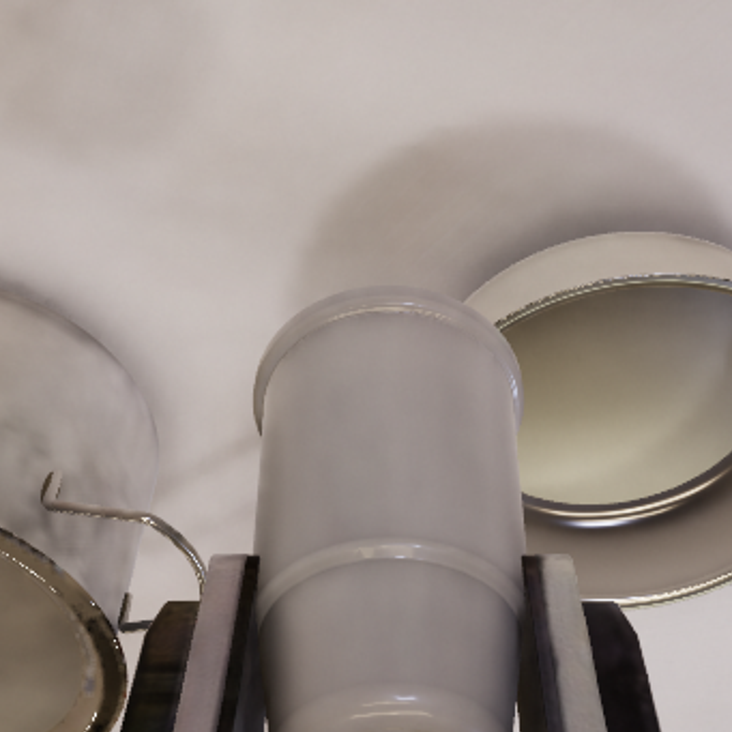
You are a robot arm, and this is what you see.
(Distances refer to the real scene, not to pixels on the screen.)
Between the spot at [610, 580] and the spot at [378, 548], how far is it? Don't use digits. Fifteen centimetres.
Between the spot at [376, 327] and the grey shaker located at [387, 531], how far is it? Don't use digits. Four centimetres.
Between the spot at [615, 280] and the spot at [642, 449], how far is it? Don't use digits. Seven centimetres.
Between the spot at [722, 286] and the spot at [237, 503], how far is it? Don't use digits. Fourteen centimetres.
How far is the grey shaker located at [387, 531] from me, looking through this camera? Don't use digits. Twelve centimetres.
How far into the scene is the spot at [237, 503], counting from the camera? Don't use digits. Twenty-seven centimetres.
